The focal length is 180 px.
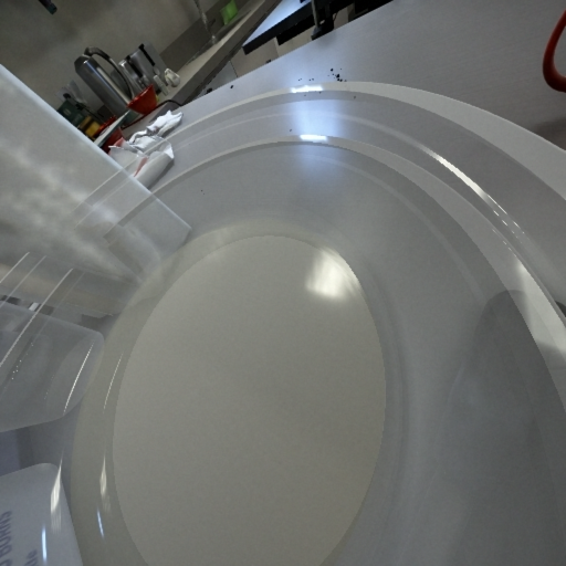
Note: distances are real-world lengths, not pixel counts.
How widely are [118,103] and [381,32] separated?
134.7 cm

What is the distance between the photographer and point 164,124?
51.3cm

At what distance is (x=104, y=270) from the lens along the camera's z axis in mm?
155

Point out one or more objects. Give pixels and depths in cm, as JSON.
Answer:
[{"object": "red bowl", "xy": [150, 100], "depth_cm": 85.8}, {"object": "silver container", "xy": [94, 73], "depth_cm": 87.6}, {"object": "red cup", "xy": [551, 70], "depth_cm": 9.8}]

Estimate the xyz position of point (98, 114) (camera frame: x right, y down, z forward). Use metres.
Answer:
(-1.028, -0.941, 1.032)

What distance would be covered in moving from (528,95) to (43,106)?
32.9 centimetres

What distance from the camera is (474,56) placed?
16.3cm

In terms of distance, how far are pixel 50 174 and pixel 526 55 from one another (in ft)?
1.181

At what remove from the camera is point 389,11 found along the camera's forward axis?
0.283 meters

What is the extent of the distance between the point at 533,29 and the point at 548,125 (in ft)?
0.414

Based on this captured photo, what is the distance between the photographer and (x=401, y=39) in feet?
0.754

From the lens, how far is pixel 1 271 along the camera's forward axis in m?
0.134

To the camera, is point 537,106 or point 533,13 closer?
point 537,106

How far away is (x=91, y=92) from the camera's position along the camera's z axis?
1.027 metres

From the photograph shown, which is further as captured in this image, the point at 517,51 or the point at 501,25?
the point at 501,25

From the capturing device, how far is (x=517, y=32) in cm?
15.6

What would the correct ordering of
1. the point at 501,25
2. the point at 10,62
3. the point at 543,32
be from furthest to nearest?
the point at 10,62 → the point at 501,25 → the point at 543,32

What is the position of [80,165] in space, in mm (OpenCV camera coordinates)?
(-154, -90, 140)
